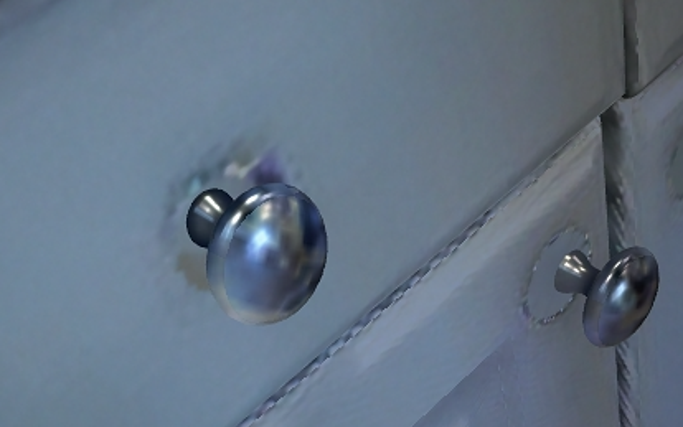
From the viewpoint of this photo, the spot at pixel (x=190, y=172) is 0.244 metres away.
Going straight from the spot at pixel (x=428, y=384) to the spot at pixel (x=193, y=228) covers 0.145 metres.
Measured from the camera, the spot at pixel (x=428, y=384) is 0.367 metres away.
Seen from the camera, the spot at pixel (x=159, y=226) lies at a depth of 0.244 metres.
